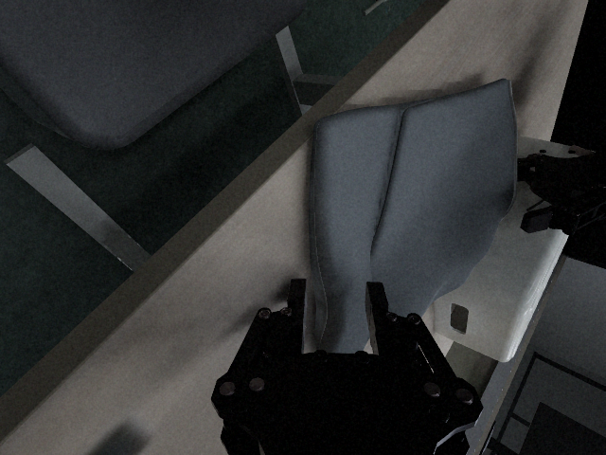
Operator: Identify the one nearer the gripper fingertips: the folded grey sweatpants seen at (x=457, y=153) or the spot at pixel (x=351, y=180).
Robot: the spot at pixel (x=351, y=180)
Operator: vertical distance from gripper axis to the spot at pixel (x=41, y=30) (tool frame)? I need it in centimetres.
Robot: 13.1 cm up
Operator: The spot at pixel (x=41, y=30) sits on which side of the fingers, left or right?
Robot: left
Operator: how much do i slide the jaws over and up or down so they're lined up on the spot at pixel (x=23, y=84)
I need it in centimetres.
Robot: 33.0 cm to the left, 8.0 cm up
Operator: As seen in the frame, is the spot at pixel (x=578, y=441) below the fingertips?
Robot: yes
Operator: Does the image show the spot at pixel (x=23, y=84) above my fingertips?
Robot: yes
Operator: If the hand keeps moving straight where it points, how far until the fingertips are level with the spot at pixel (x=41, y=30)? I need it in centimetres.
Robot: about 24.6 cm
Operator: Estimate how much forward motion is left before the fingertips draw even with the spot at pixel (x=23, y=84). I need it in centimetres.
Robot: about 22.9 cm
